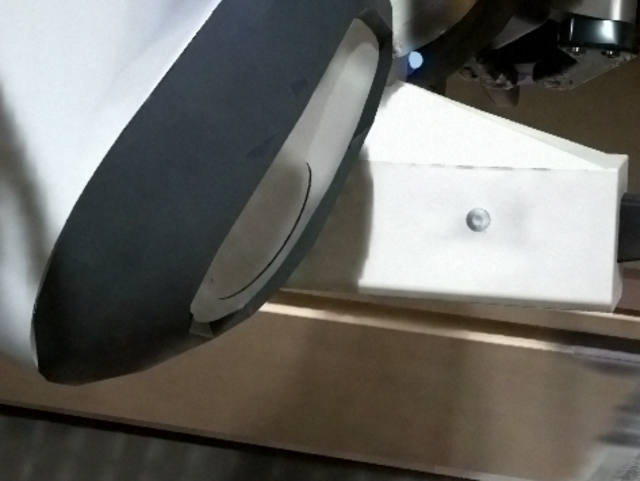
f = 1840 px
**Question:** the depth at the spot at pixel (632,125)?
**Answer:** roughly 750 mm

**Question:** distance from camera to the spot at pixel (286,316)?
**Answer:** roughly 952 mm

**Question:** camera to the spot at pixel (4,100) distance pls
**Answer:** roughly 337 mm

**Question:** nearer the camera? the spot at pixel (413,105) or the spot at pixel (154,191)
**Answer:** the spot at pixel (154,191)

**Question:** the depth at the spot at pixel (213,61)?
**Answer:** roughly 342 mm

**Question:** Guess how far the spot at pixel (378,81) is from the lens.
**Answer:** roughly 391 mm

